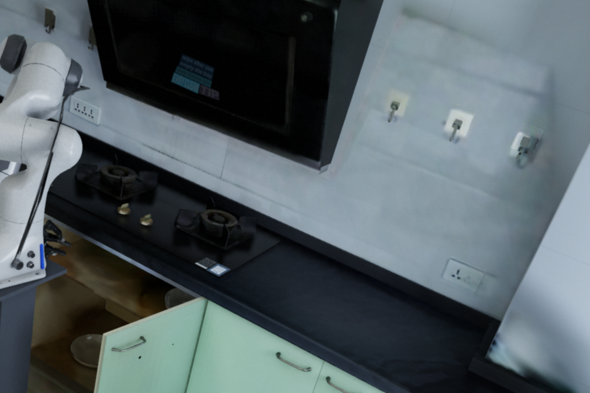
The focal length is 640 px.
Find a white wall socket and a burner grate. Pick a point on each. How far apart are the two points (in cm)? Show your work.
White wall socket: at (456, 270), depth ≈ 201.3 cm
Burner grate: at (188, 218), depth ≈ 210.2 cm
Difference in the image plane ≈ 87.2 cm
Depth difference = 210.2 - 201.3 = 8.9 cm
Total distance = sqrt(difference in the image plane^2 + depth difference^2) = sqrt(87.2^2 + 8.9^2) = 87.7 cm
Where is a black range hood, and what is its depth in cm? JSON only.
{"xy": [276, 81], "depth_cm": 188.9}
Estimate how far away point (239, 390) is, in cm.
191.4
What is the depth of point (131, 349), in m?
1.700
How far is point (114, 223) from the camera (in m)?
2.033
